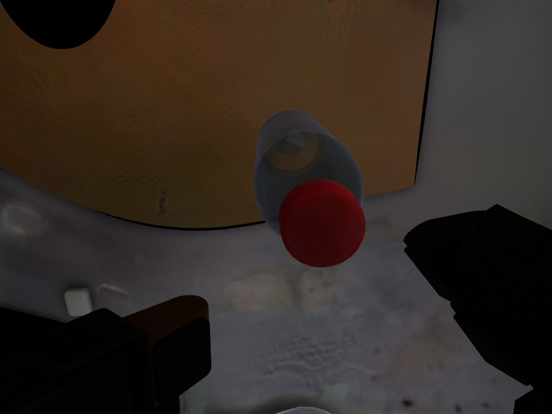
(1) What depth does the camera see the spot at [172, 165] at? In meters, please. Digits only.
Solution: 0.383
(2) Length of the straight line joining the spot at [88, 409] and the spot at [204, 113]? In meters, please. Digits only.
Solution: 0.306
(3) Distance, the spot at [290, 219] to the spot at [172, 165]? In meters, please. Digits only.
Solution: 0.250
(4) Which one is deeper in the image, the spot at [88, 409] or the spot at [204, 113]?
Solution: spot at [204, 113]
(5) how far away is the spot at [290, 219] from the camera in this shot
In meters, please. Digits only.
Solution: 0.165
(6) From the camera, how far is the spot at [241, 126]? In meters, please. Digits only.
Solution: 0.372
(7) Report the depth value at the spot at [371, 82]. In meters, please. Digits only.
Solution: 0.361
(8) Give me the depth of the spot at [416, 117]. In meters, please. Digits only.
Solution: 0.374
